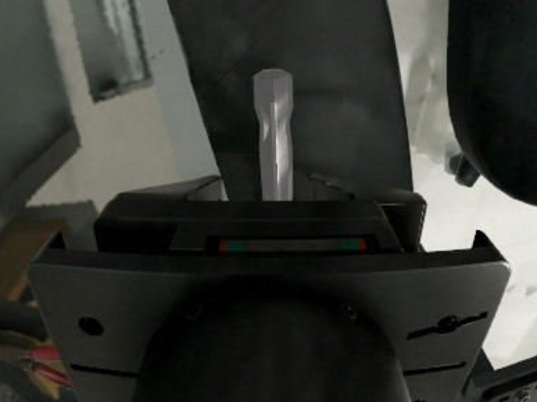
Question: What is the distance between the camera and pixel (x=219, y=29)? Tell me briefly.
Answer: Pixel (x=219, y=29) sits about 17.8 cm away.

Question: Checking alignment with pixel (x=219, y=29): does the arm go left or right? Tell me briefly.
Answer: From what I can see, left.

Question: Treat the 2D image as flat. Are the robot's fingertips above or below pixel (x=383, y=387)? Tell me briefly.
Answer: In the 2D image, the robot's fingertips are above pixel (x=383, y=387).

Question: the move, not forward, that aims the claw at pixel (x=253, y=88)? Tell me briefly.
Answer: Jog 0.6 cm to the left and 3.8 cm up.

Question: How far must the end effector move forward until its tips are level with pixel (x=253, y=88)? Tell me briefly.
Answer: About 2.5 cm.

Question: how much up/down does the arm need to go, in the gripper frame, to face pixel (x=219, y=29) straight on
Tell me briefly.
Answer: 6.4 cm up relative to the gripper axis.

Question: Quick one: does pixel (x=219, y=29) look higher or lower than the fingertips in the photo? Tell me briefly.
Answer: Pixel (x=219, y=29) is higher in the photo.

